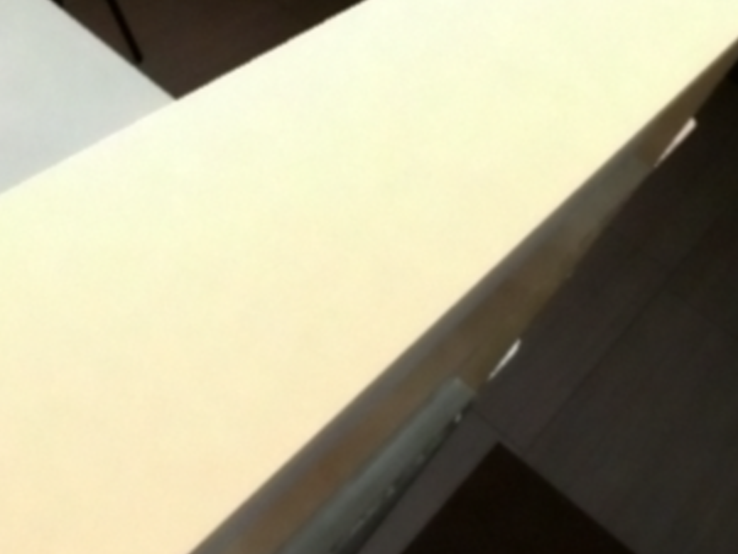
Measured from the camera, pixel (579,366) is 171.5 cm away.
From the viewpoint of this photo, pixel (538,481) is 151.5 cm away.
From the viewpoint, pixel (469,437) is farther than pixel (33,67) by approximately 43.9 cm.
